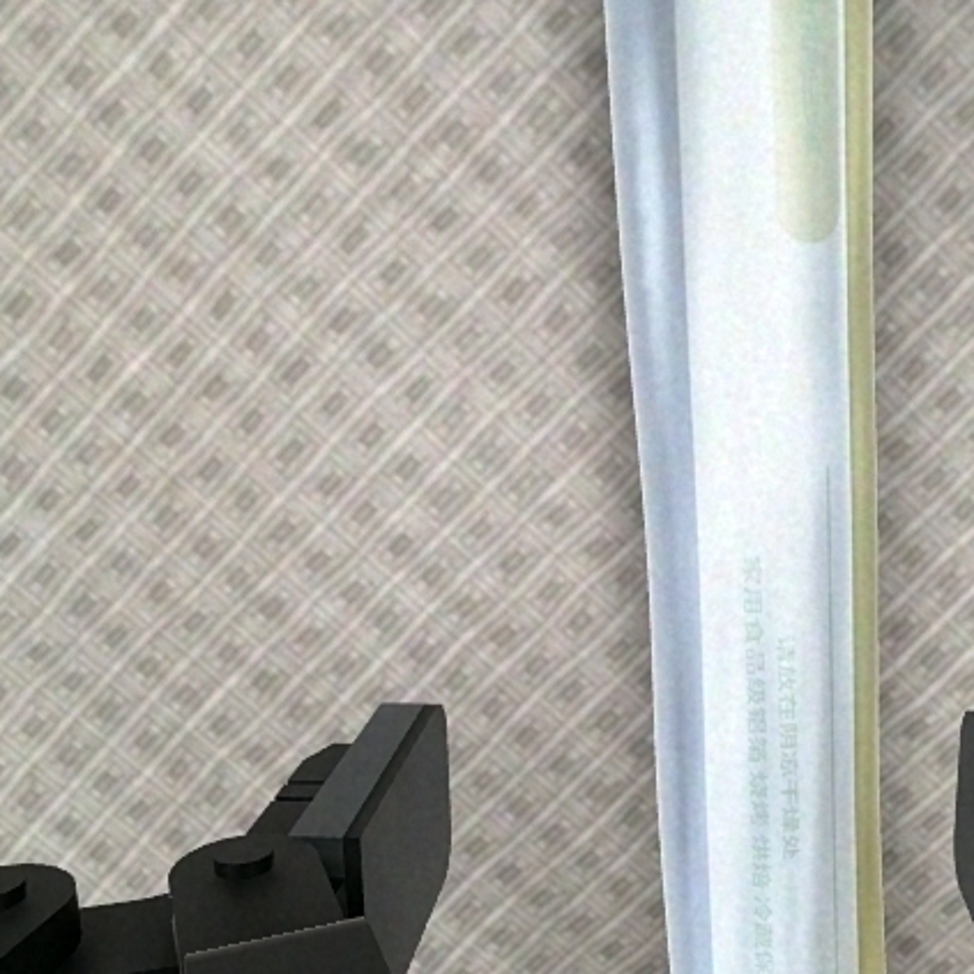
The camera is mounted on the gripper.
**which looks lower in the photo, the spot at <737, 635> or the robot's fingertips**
the robot's fingertips

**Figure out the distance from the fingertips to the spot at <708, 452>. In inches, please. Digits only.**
2.1

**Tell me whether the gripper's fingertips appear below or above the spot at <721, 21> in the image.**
below

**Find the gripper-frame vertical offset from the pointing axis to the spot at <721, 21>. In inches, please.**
up 3.5

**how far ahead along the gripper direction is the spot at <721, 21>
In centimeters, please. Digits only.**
4.0

